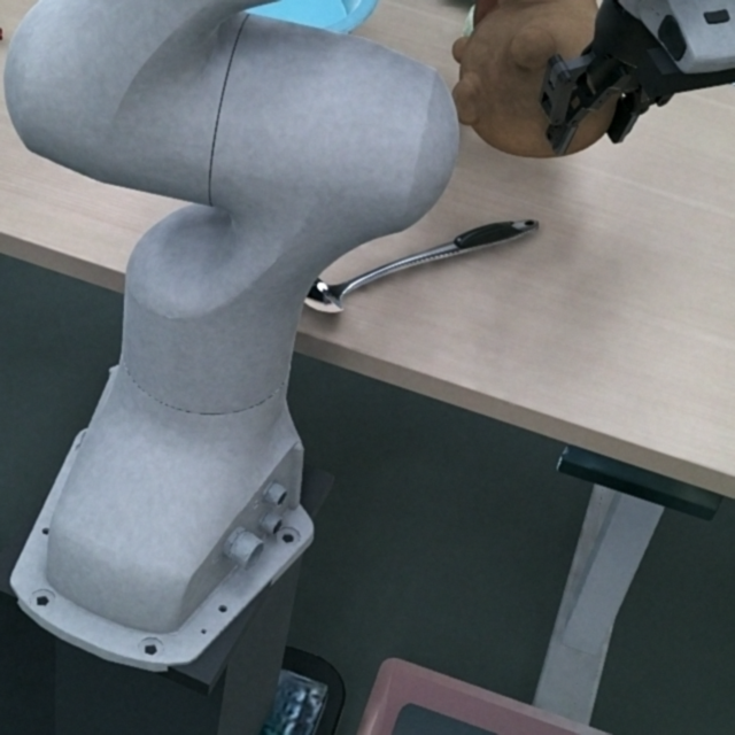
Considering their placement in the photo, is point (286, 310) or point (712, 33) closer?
point (286, 310)

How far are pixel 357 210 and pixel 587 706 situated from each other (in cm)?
114.6

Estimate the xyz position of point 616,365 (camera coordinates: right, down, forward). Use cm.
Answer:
(20.7, -0.1, 125.3)

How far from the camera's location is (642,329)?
129.0cm

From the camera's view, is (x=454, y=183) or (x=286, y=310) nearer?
(x=286, y=310)

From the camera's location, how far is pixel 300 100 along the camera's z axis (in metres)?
0.796

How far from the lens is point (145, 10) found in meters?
0.755

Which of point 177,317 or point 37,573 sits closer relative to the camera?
point 177,317

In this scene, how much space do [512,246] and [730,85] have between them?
397 mm

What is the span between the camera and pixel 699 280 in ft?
4.422

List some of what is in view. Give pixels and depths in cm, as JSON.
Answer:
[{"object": "metal ladle", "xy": [500, 231], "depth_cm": 133.1}]

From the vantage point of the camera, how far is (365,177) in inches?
31.75

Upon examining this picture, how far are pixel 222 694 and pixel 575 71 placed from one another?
547 mm

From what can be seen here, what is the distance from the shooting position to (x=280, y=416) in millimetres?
1002

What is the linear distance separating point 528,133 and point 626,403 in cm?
24.1

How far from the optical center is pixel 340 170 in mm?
804

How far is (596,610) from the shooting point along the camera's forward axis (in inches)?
71.36

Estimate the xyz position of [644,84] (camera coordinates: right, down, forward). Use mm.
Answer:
(205, -209, 1112)
